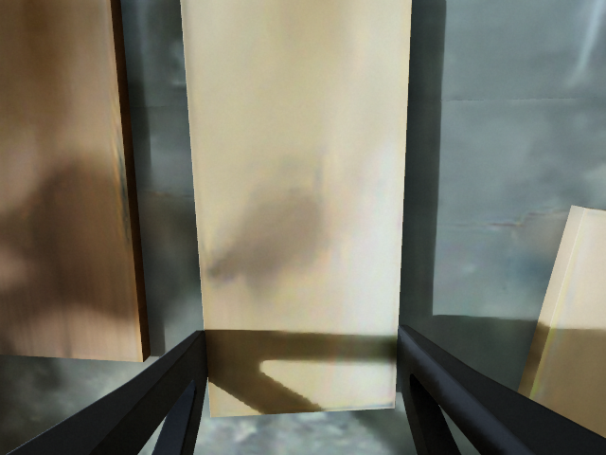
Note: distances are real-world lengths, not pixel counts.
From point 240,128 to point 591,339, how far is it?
0.419 ft

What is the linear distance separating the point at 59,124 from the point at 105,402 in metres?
0.092

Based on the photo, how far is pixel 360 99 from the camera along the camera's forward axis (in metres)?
0.095

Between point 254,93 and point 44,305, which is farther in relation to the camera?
point 44,305

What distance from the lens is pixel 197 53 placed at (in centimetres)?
9.2

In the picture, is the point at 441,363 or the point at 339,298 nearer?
the point at 441,363

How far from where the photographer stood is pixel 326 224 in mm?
102

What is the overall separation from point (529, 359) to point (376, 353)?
0.055m

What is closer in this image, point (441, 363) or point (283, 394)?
point (441, 363)

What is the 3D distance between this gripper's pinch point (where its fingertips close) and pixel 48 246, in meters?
0.096

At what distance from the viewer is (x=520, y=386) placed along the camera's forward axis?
0.120 m

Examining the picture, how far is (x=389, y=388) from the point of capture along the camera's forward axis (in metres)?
0.112

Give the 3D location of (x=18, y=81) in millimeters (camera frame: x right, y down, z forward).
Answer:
(-93, -48, 111)

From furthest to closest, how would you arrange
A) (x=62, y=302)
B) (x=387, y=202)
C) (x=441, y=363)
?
(x=62, y=302) → (x=387, y=202) → (x=441, y=363)

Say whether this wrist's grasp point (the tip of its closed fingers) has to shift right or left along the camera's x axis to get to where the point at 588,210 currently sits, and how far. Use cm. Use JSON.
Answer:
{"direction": "right", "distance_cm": 8.5}

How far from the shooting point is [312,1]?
0.091 m

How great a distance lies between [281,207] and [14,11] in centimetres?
10.4

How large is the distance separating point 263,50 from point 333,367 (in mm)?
97

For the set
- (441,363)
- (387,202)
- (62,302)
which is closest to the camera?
(441,363)

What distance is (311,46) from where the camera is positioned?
9.3 cm

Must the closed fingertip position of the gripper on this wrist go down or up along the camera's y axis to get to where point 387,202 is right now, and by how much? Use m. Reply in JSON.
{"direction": "up", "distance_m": 0.045}

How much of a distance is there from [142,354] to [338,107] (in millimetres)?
112

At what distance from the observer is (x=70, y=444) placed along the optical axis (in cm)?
5.4

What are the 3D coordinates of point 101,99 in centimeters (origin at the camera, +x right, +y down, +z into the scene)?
(-6.5, -4.1, 11.0)

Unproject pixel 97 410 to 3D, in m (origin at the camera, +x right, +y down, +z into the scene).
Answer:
(-0.038, 0.034, 0.063)

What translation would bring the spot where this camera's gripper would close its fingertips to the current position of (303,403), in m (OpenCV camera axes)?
(0.000, 0.021, 0.002)

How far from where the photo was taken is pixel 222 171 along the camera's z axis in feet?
0.323
